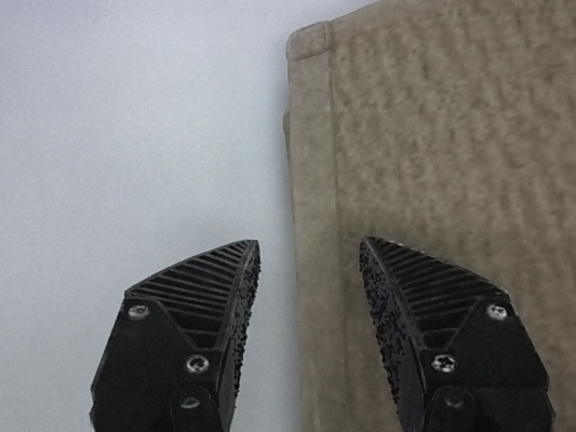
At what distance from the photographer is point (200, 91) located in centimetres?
28.0

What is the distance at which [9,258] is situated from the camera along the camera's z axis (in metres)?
0.288

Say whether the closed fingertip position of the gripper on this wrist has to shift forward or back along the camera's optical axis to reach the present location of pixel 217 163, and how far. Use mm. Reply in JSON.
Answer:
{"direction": "forward", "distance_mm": 60}

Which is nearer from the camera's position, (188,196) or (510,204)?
(510,204)

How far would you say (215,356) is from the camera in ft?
0.447

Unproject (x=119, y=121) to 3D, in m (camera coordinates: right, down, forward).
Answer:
(-0.074, -0.042, 0.290)

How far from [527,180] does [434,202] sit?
29mm

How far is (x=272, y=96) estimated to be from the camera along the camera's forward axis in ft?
0.872

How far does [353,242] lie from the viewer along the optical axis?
216 millimetres

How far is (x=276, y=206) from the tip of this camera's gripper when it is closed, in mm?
48

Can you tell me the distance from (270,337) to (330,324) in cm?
3.2

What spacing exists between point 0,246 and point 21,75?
0.087 metres

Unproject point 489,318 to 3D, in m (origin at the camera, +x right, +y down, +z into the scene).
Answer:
(0.046, 0.023, 0.149)

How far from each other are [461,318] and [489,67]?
100mm

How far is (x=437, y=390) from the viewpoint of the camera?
12.8 cm

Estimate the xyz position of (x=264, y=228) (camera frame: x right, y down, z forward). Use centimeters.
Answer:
(-0.9, 0.5, 24.9)

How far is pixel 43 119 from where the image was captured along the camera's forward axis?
307 millimetres

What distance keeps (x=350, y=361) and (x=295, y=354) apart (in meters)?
0.030

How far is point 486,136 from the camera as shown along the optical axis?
0.210 m

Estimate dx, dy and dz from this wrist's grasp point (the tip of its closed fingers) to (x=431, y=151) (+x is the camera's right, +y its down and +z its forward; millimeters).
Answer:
(40, -32, 10)

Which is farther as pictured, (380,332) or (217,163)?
(217,163)

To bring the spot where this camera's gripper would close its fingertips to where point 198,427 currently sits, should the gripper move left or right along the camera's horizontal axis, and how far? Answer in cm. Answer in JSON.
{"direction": "left", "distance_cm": 2.3}

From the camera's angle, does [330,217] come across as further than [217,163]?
No

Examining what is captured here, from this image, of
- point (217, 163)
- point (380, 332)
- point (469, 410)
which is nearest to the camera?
point (469, 410)

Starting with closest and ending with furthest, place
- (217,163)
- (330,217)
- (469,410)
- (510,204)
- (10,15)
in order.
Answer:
(469,410) → (510,204) → (330,217) → (217,163) → (10,15)

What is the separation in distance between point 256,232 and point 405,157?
6.5cm

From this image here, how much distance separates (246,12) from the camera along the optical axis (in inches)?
11.17
